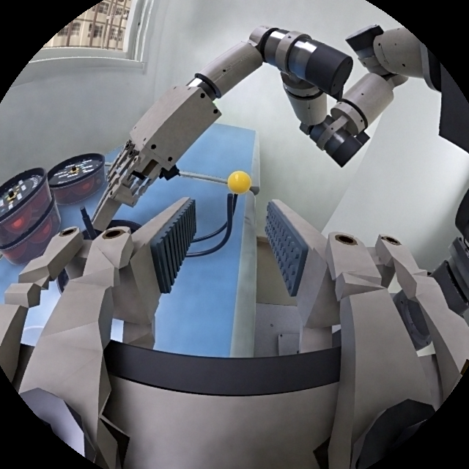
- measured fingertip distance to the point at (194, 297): 4.2 inches
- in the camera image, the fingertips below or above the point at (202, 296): above
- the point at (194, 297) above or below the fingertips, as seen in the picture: below
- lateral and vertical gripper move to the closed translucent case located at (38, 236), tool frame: 9.5 inches to the left and 1.0 inches down
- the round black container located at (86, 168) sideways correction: 10.3 inches to the left
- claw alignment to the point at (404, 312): 11.8 inches to the right and 6.9 inches down
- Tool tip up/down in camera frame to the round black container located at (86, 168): up
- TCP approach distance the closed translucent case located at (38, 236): 1.1 inches
